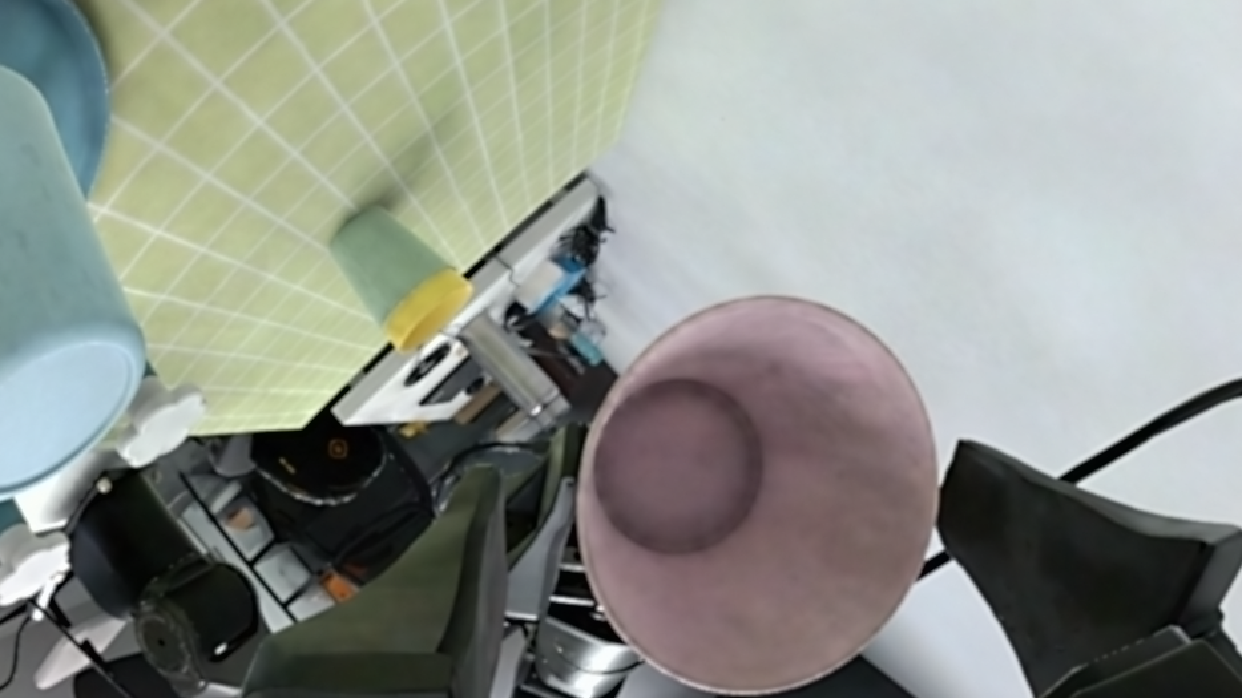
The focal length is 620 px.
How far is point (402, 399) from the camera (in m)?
1.290
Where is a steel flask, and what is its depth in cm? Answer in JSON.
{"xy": [491, 338], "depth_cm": 113.3}
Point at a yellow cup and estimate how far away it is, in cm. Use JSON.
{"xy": [406, 326], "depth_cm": 43.2}
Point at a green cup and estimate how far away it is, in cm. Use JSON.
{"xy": [378, 271], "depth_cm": 43.0}
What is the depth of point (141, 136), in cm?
21.0
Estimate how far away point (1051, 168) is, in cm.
27.1
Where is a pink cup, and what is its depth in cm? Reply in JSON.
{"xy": [801, 552], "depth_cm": 14.7}
